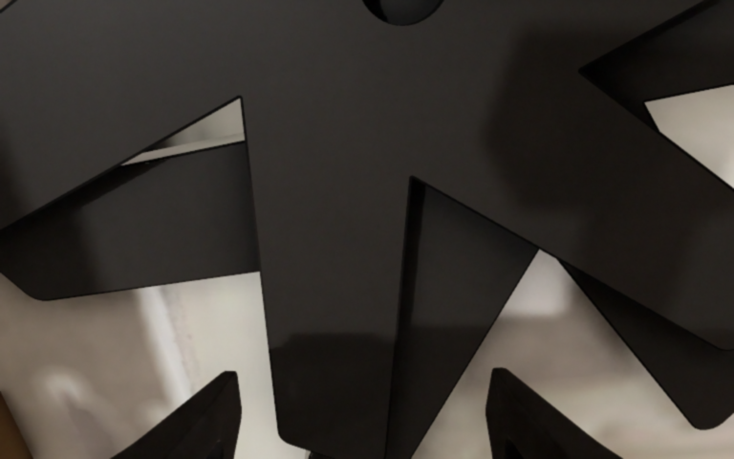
pixel column 195, row 55 L-R distance from jaws: 0.031 metres to the left
pixel column 195, row 55 approach depth from the fingertips: 0.009 metres
lateral correction for pixel column 490, row 151: 0.026 metres to the right
pixel column 490, row 151 forward distance from tips along the approach axis: 0.009 metres
pixel column 284, row 439 side relative to gripper (left/right): left
